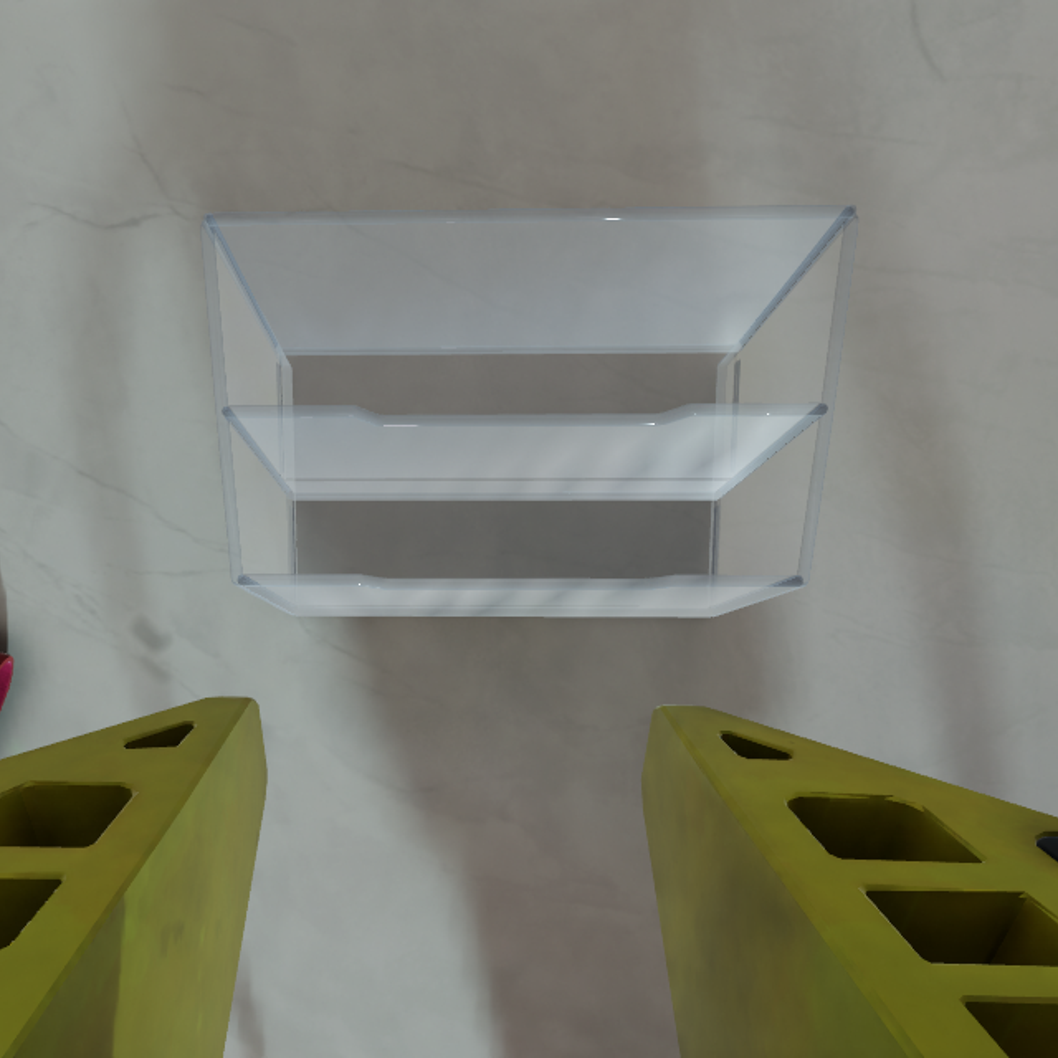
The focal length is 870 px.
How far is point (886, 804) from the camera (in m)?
0.069
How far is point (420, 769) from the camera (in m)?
0.217
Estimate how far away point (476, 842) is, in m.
0.219
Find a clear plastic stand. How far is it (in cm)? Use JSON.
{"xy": [539, 399], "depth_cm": 18.8}
